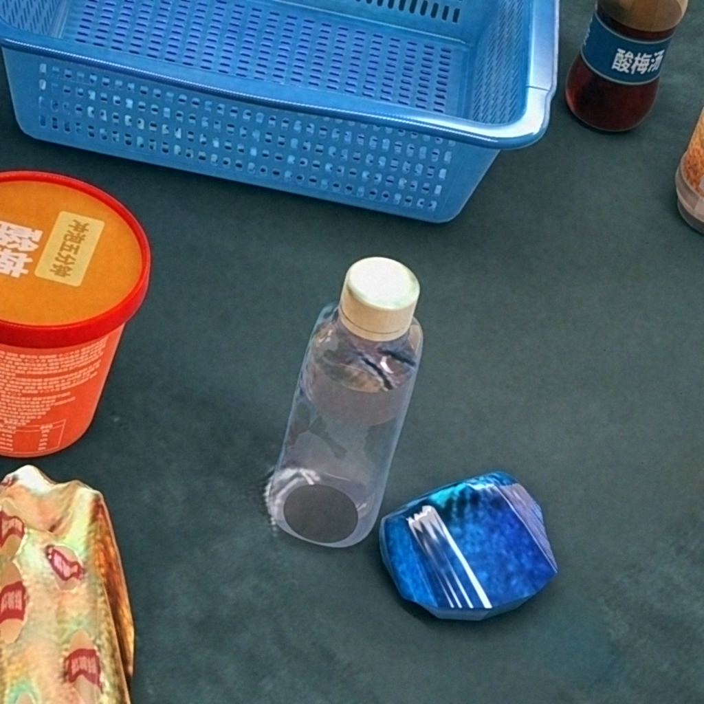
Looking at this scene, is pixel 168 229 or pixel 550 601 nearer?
pixel 550 601

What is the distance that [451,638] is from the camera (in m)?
1.117

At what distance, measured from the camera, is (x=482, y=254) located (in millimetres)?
1332

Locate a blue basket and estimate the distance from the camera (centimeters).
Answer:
(485, 74), 140.8 centimeters

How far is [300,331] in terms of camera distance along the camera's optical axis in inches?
49.42

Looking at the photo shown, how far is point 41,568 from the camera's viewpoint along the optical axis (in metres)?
1.034

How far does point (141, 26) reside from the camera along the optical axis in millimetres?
1419

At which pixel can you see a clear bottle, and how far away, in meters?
(342, 471), 1.091 meters

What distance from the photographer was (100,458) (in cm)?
115.8

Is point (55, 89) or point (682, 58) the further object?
point (682, 58)

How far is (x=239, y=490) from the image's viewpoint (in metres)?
1.161

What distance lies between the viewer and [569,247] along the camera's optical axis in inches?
53.25

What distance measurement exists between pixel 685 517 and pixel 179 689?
32.0 centimetres

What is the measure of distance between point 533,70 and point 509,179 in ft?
0.360

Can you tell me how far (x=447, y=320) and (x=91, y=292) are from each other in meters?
0.275

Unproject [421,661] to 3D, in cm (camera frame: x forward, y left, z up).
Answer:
(110.2, -3.6, -16.0)

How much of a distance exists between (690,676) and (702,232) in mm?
361

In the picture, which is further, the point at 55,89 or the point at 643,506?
the point at 55,89

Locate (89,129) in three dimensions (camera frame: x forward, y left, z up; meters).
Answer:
(1.340, 0.165, 0.140)
